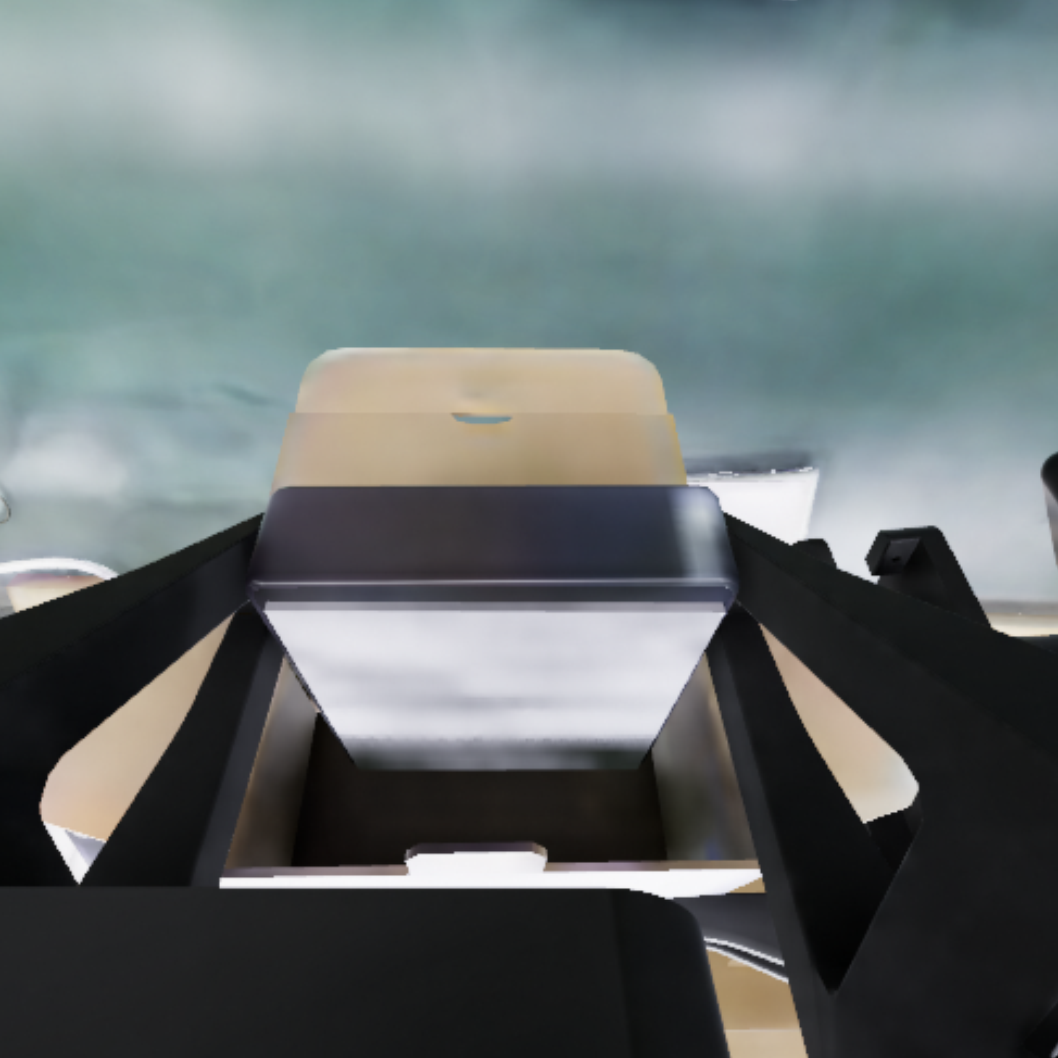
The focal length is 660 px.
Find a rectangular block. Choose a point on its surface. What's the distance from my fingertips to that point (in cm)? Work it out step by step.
Where the fingertips would meet: pixel (496, 537), depth ≈ 11.6 cm
Rectangular block: pixel (474, 691), depth ≈ 11.8 cm
Forward = object depth - fingertip depth = 11.8 - 11.6 = 0.2 cm
Right of the fingertips ≈ -0.4 cm
Down from the fingertips ≈ 2.8 cm
Distance = √(forward² + right² + down²) = √(0.2² + (-0.4)² + 2.8²) = 2.8 cm
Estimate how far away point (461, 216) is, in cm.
29.5
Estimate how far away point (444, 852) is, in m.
0.10
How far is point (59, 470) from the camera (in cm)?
35.7
